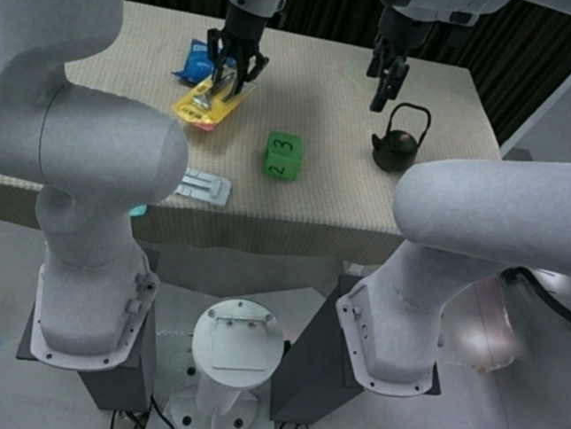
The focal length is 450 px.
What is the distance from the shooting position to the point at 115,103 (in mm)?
446

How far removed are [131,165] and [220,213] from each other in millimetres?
444

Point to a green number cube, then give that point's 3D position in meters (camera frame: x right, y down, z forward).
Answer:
[281, 155], at (-0.007, -0.116, 0.902)

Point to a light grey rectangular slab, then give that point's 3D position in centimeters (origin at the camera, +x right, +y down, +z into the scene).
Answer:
[204,187], at (-15.9, -5.2, 88.2)

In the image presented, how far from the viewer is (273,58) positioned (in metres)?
1.172

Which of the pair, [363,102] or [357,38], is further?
[357,38]

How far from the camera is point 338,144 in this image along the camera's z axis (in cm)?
104.9

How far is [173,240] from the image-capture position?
98.2cm

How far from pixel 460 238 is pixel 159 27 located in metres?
0.957

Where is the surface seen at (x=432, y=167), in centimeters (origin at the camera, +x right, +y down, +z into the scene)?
(16.6, -5.3, 51.4)

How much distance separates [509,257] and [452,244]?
59mm

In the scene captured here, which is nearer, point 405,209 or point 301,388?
point 405,209

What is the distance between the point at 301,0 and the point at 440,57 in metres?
0.583

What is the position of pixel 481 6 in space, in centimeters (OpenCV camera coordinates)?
(22.8, -24.1, 53.7)

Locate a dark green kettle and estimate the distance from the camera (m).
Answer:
(384, 152), 1.008 m

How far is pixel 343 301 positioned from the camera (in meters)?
0.808

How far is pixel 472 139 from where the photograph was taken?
117.1 centimetres

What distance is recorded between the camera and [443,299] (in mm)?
656

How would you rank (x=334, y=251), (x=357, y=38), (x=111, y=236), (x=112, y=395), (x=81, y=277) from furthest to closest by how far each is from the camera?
(x=357, y=38)
(x=112, y=395)
(x=334, y=251)
(x=81, y=277)
(x=111, y=236)

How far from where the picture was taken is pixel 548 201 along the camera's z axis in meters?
0.414
